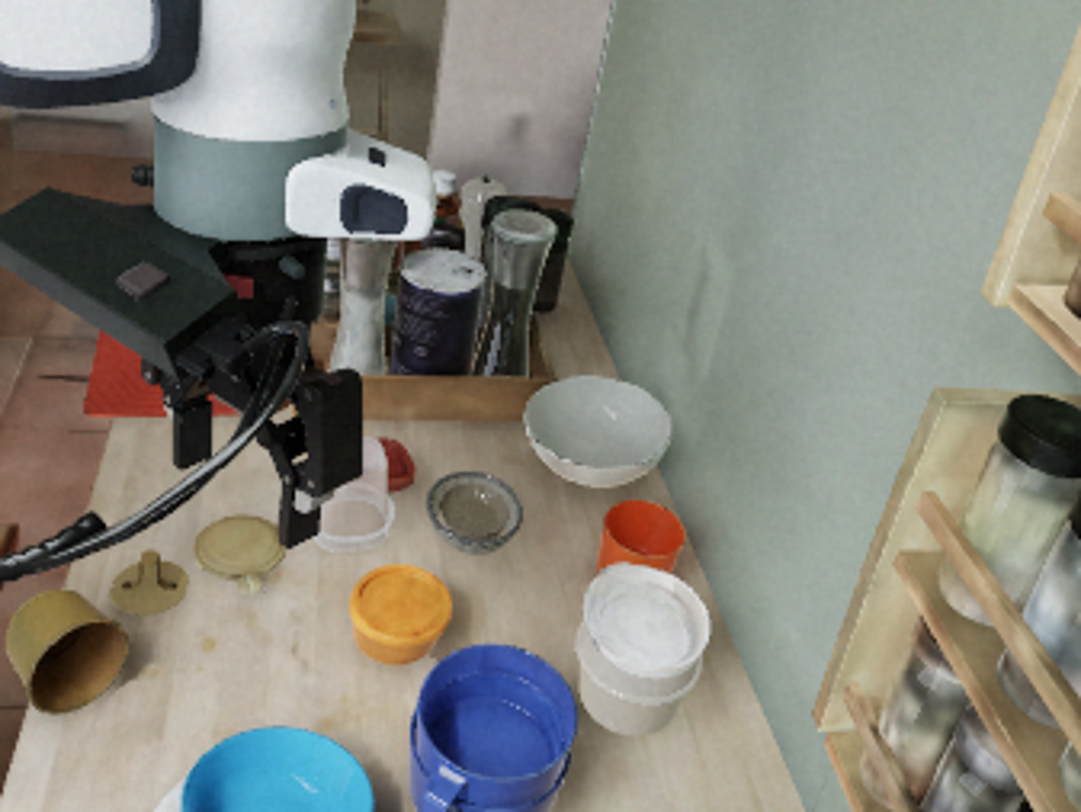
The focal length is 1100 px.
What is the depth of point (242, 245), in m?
0.503
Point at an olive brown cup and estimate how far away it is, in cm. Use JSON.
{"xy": [72, 640], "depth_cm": 80.1}
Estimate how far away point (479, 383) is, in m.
1.108
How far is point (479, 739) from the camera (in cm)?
75.6
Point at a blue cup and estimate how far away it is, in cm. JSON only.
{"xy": [514, 723], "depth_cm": 77.3}
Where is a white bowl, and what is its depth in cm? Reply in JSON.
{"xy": [595, 412], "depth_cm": 113.7}
